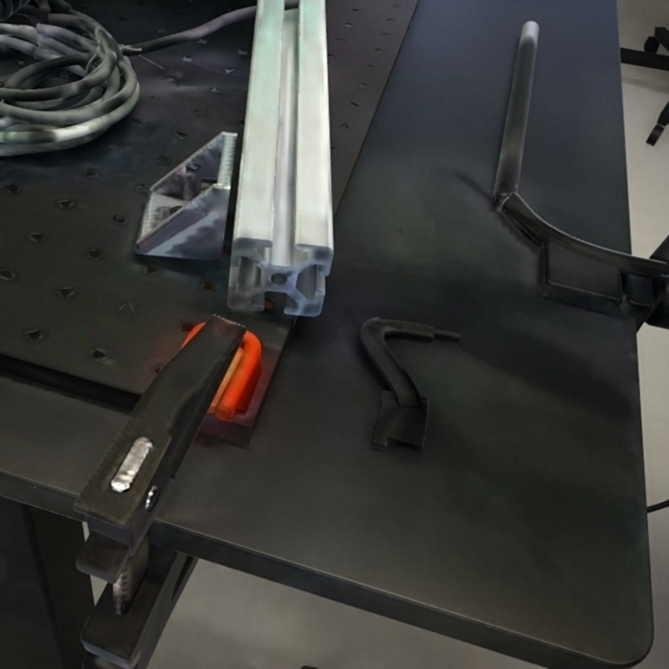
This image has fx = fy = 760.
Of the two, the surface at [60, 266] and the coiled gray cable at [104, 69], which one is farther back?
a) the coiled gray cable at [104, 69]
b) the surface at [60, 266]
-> a) the coiled gray cable at [104, 69]
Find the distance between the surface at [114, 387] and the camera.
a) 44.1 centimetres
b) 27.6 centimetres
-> b) 27.6 centimetres
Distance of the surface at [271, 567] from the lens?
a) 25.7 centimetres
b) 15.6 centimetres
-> a) 25.7 centimetres
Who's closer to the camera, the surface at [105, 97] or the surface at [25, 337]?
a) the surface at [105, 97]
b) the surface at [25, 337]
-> b) the surface at [25, 337]
